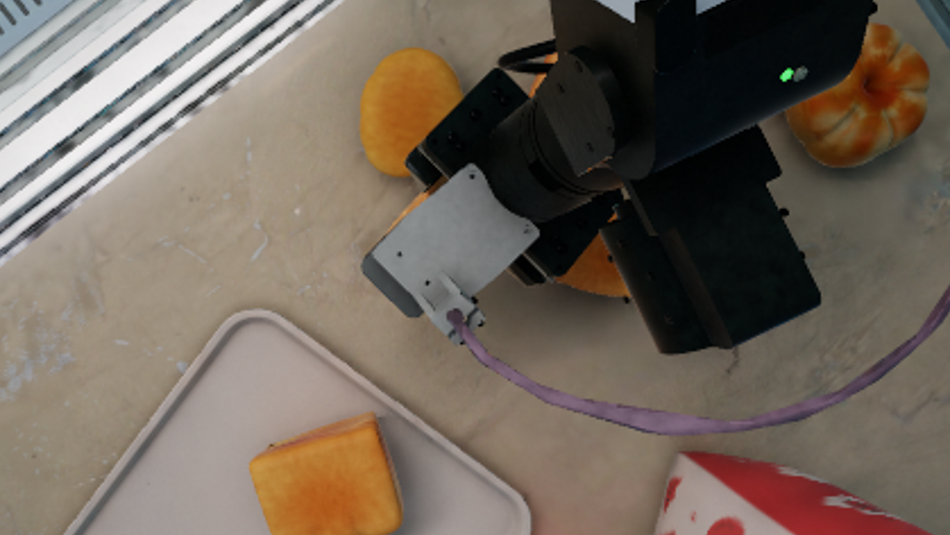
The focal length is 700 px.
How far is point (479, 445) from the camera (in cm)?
50.2
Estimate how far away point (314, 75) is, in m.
0.49
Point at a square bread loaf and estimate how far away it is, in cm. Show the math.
Position in the image: (320, 477)
Edges: (263, 512), (394, 468)
Apparent size = √((394 − 263)² + (512 − 468)²) = 138 px
Real size ≈ 8.8 cm
Distance = focal length × real size / apparent size = 700 × 8.8 / 138 = 44.6 cm
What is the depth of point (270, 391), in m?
0.49
